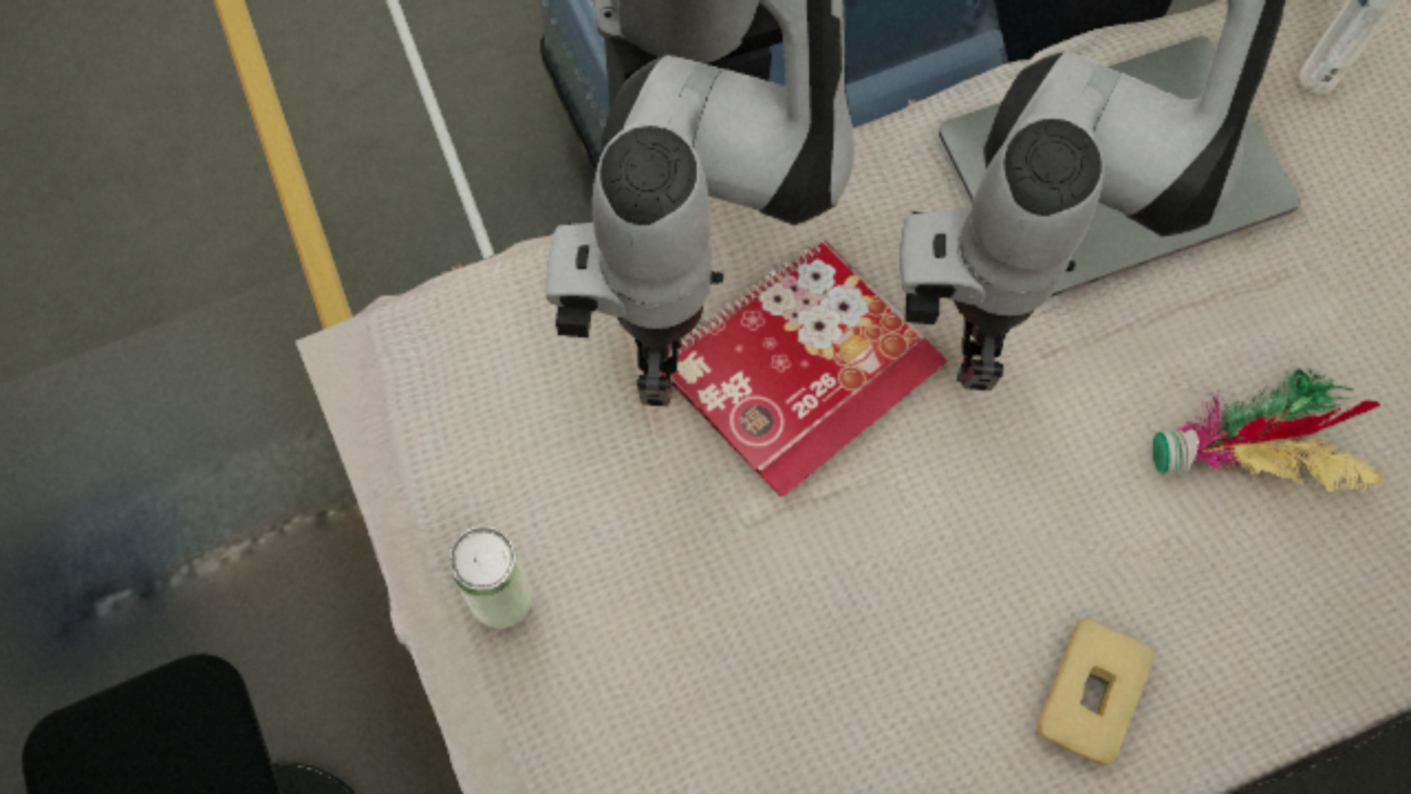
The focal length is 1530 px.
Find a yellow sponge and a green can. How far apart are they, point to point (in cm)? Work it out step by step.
Yellow sponge: at (1123, 678), depth ≈ 130.7 cm
Green can: at (483, 570), depth ≈ 121.9 cm
Difference in the image plane ≈ 54.5 cm
Depth difference = 130.7 − 121.9 = 8.8 cm
Straight-line distance = √(difference in the image plane² + depth difference²) = √(54.5² + 8.8²) = 55.2 cm
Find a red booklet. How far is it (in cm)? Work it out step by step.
Location: (841, 331)
Edges: (716, 430), (880, 295)
Apparent size = √((880 − 716)² + (430 − 295)²) = 212 px
Actual size ≈ 20.8 cm
Distance = focal length × actual size ÷ apparent size = 1530 × 20.8 ÷ 212 = 150.1 cm
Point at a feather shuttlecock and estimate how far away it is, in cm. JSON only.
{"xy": [1248, 444], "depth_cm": 138.6}
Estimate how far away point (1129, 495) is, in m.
1.401
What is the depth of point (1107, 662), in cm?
131.2
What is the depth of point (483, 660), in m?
1.338
